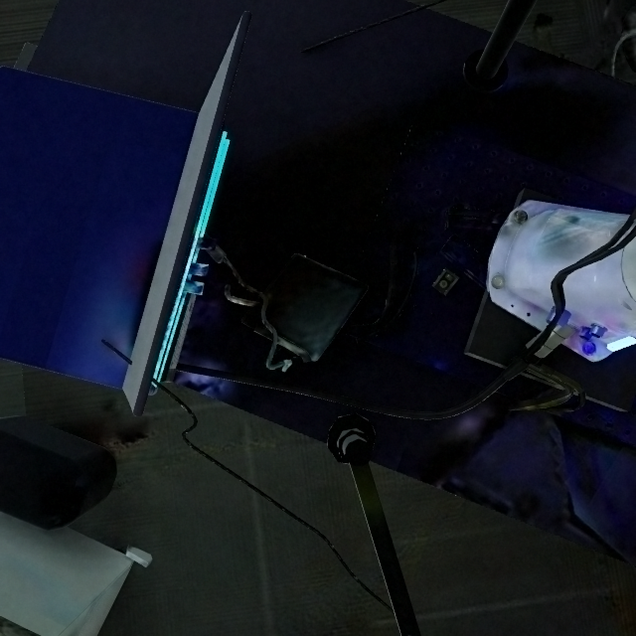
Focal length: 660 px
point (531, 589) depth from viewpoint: 63.2in.
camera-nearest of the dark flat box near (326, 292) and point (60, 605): The dark flat box near (326, 292).
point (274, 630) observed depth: 62.6in.
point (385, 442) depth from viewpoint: 32.9in.
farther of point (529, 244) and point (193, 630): Point (193, 630).
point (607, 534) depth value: 32.4in.
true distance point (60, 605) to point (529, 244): 40.5in.
